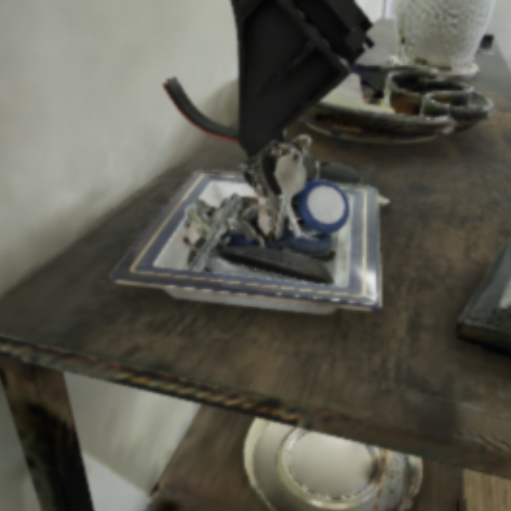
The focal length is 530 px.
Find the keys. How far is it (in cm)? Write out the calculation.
Position in the image: (319, 207)
Edges: (266, 145), (320, 233)
Size in pixels = sqrt((320 - 266)^2 + (233 - 145)^2) = 103 px
Physical size ≈ 6.5 cm
Distance from the camera = focal length * physical size / size in pixels = 530 * 6.5 / 103 = 33.4 cm
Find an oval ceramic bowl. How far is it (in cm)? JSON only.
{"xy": [413, 101], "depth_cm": 60.1}
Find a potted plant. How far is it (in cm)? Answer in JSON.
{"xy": [442, 33], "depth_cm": 87.8}
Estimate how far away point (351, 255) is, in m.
0.314
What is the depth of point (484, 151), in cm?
58.4
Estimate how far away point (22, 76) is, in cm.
29.3
